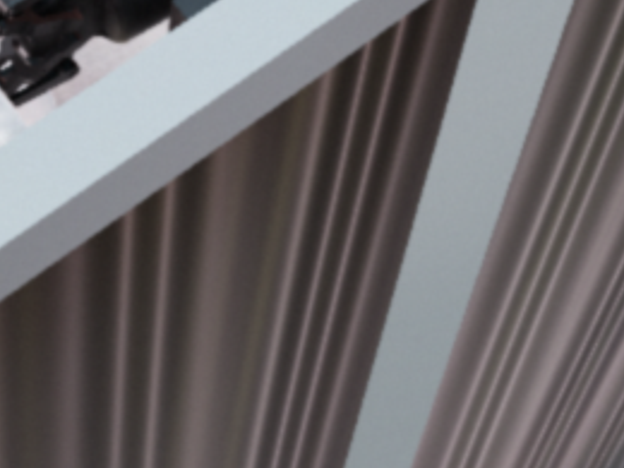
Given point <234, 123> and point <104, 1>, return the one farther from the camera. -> point <104, 1>
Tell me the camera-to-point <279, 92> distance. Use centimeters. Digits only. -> 72.4
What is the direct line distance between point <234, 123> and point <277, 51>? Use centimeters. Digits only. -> 2.8
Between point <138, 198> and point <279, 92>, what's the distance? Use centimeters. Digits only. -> 5.3
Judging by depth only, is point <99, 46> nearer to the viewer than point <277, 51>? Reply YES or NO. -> NO
